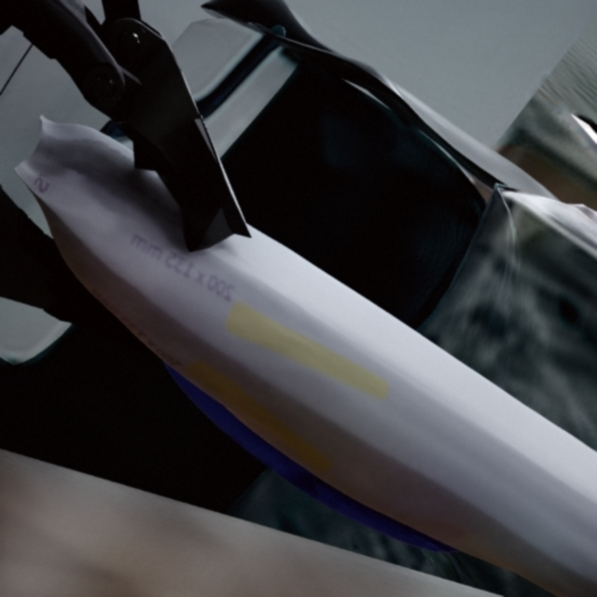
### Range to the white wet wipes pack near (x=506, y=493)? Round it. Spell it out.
Twenty-nine centimetres.

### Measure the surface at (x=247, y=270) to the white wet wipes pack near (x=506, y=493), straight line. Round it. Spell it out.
Eight centimetres.

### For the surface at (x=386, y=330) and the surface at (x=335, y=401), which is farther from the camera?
The surface at (x=386, y=330).

